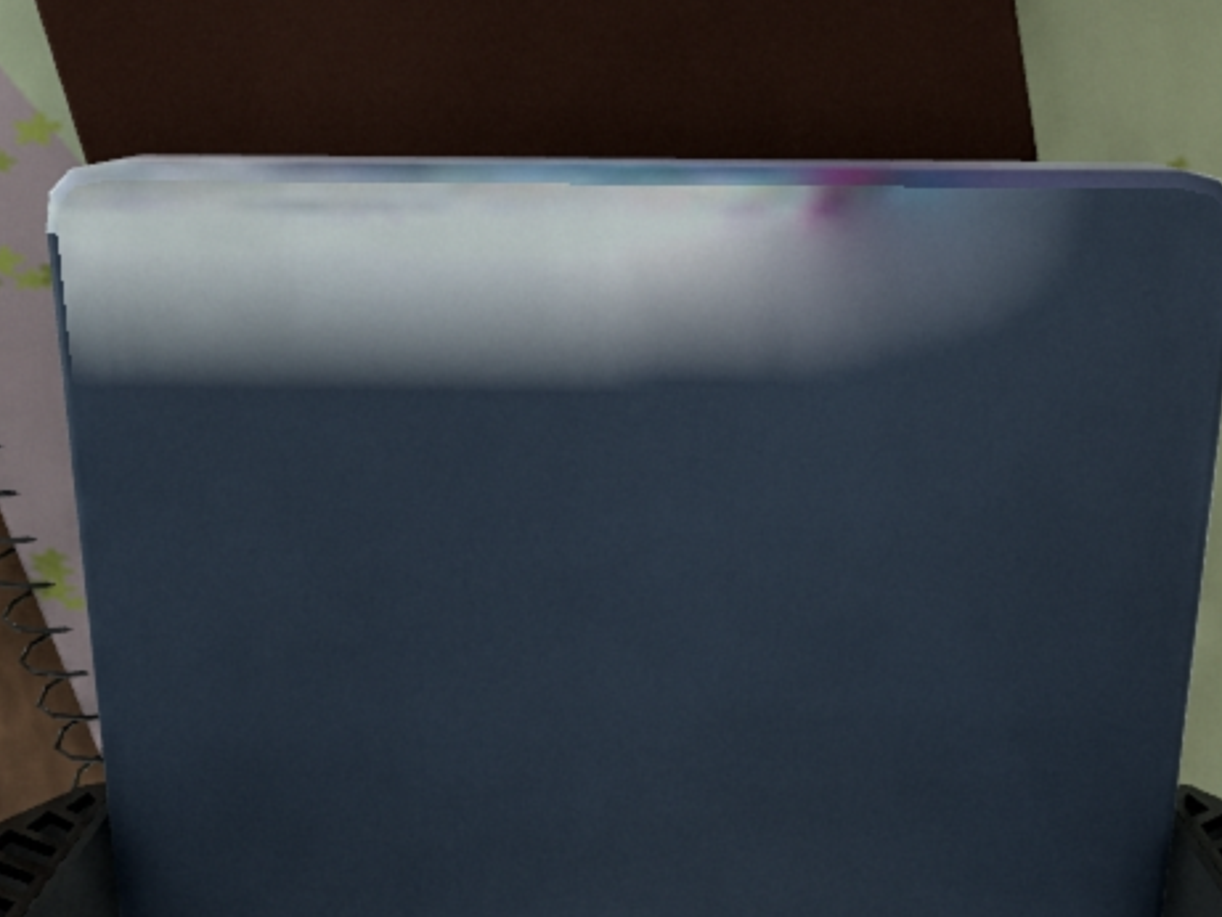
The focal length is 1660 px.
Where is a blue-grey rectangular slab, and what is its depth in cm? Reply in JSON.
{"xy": [772, 703], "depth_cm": 15.7}
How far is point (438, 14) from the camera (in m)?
0.187
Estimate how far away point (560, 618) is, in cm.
15.5
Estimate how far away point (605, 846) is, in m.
0.163
